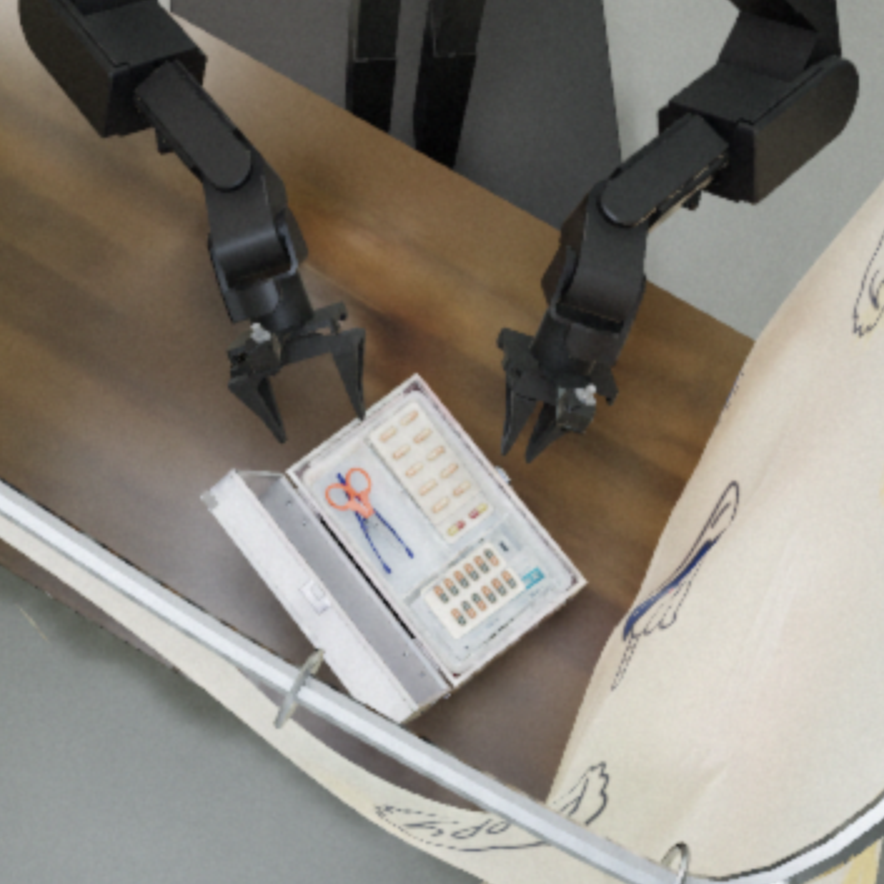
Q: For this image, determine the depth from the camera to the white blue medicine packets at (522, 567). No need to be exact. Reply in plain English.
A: The camera is 1.7 m from the white blue medicine packets at (522, 567).
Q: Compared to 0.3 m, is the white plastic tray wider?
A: No.
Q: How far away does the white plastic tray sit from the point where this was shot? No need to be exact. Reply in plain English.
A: The camera is 1.7 m from the white plastic tray.
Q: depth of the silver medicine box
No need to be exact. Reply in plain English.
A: Its depth is about 1.6 m.
